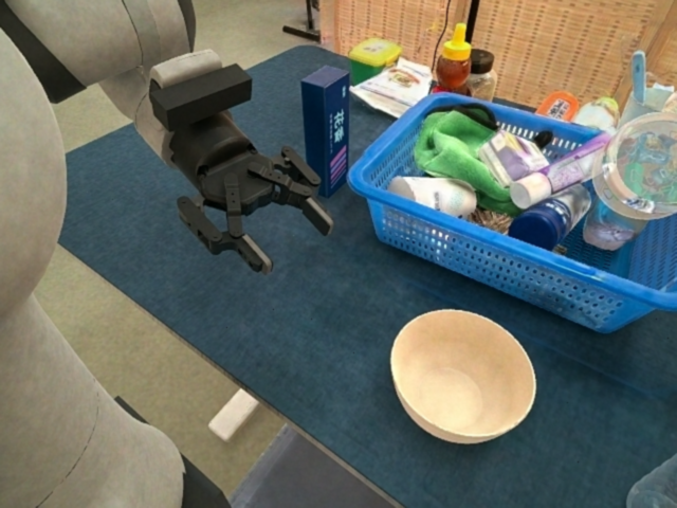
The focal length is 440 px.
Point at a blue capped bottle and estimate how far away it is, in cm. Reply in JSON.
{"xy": [574, 204], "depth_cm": 49.5}
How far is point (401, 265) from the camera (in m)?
0.529
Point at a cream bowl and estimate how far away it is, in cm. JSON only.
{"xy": [477, 361], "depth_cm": 41.6}
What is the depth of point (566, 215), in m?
0.462
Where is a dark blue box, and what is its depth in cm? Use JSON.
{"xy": [326, 157], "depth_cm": 57.1}
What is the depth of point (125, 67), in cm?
40.8
